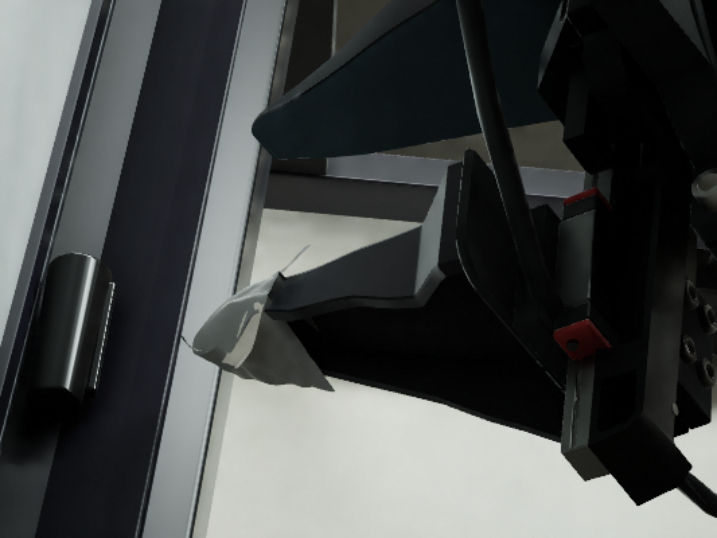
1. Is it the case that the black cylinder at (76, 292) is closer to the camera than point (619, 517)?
yes
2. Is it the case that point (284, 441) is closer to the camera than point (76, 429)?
no
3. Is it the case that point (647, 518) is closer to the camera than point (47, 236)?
no
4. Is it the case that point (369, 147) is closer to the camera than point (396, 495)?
yes
